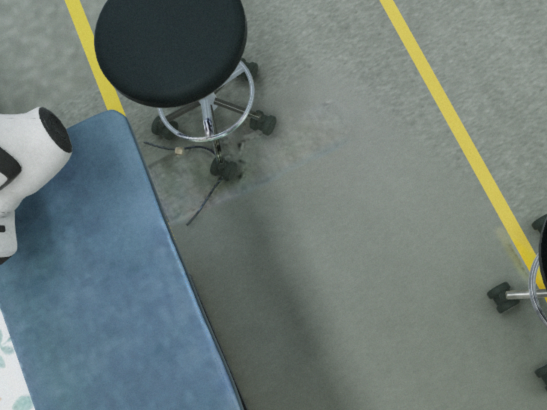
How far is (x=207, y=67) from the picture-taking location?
1.399 metres

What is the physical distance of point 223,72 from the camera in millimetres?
1407

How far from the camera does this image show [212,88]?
4.657 feet

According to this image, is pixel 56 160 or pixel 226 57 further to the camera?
pixel 226 57

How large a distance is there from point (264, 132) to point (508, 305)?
69.4cm

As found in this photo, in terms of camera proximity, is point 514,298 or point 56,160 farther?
point 514,298

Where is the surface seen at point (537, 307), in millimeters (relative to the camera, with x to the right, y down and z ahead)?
(539, 208, 1507)

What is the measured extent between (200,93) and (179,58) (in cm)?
8.2

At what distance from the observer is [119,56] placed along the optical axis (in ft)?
4.709

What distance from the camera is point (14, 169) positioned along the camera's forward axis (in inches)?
34.28

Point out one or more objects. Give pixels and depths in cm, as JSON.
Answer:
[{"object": "stool", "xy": [181, 25], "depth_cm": 143.4}]

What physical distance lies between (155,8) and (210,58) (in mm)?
172

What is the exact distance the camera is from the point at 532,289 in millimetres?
1518

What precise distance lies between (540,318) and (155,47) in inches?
37.64

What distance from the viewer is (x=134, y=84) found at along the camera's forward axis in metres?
1.413

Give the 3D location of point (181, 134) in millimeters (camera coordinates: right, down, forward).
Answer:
(-221, -170, 1731)

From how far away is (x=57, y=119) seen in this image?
92.6 centimetres

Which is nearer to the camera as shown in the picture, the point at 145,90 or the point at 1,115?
the point at 1,115
